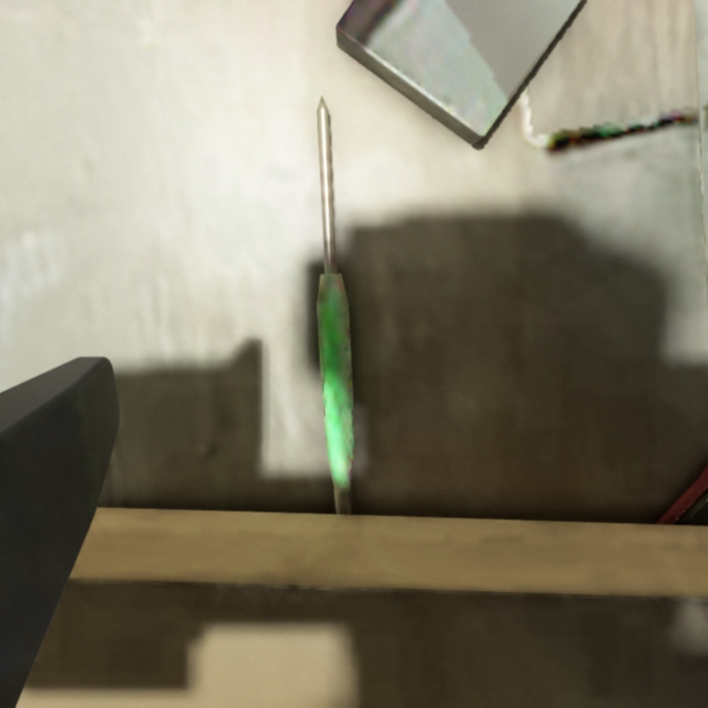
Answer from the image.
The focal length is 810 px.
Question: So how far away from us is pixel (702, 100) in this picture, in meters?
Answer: The camera is separated from pixel (702, 100) by 0.222 m.

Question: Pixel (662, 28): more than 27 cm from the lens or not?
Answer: nope

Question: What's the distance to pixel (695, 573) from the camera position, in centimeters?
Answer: Measured from the camera, pixel (695, 573) is 18.0 cm away.

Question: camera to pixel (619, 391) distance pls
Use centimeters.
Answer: The camera is separated from pixel (619, 391) by 21.3 cm.

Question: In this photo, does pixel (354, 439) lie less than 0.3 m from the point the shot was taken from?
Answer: yep

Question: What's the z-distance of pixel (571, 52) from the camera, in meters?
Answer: Measured from the camera, pixel (571, 52) is 0.200 m away.

